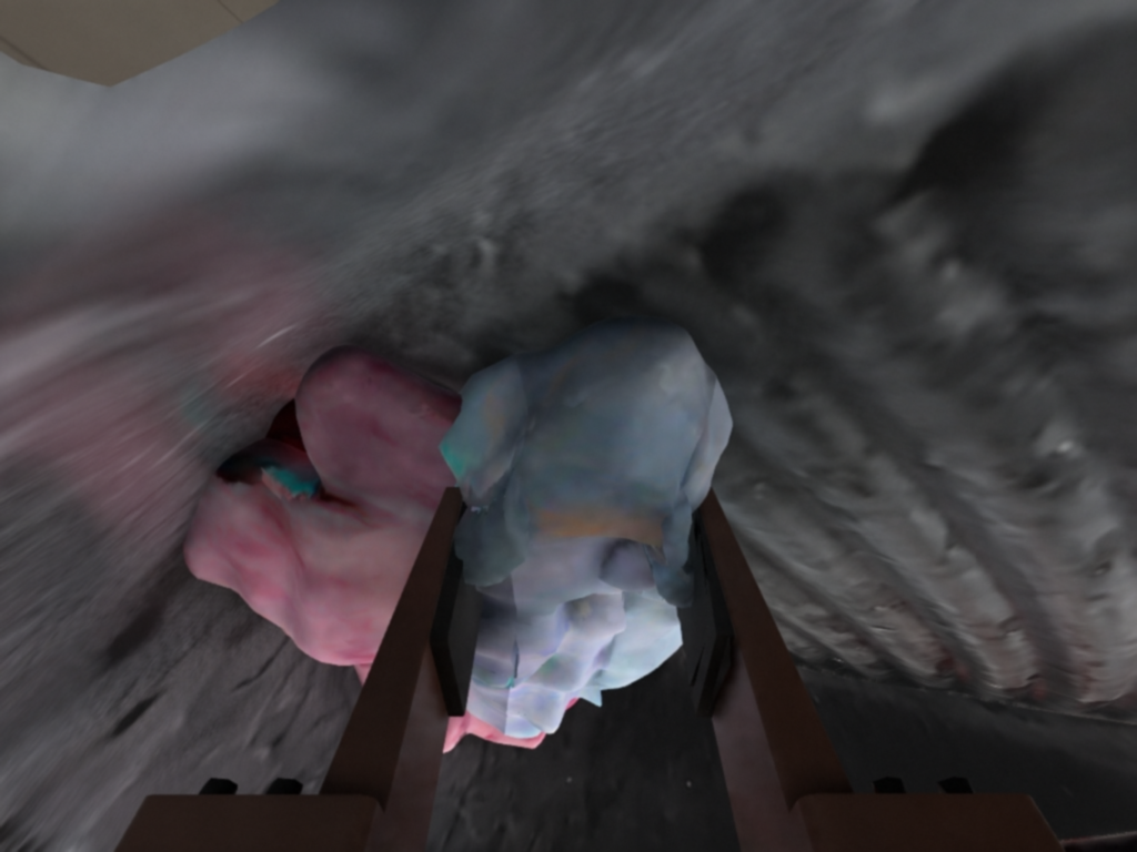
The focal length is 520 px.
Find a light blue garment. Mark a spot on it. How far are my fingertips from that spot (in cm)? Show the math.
Where the fingertips would meet: pixel (578, 533), depth ~ 12.0 cm
Light blue garment: pixel (580, 499), depth ~ 9.6 cm
Ahead = object depth - fingertip depth = 9.6 - 12.0 = -2.4 cm
Right of the fingertips ~ 0.0 cm
Down from the fingertips ~ -1.1 cm
Distance = sqrt(ahead**2 + right**2 + down**2) = sqrt((-2.4)**2 + 0.0**2 + (-1.1)**2) = 2.6 cm
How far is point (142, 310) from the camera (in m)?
0.03
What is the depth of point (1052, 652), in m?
0.17
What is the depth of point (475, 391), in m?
0.11
